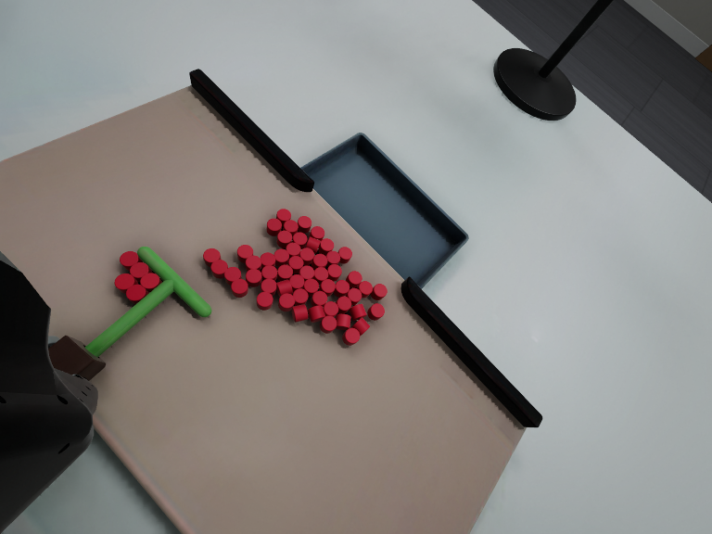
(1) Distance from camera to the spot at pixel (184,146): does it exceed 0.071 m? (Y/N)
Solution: Y
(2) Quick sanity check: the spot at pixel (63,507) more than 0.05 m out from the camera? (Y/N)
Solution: Y
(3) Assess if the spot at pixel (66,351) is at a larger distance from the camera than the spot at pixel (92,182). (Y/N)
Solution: N
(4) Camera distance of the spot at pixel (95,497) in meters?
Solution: 0.110 m
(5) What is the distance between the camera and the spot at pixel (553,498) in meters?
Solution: 0.149 m
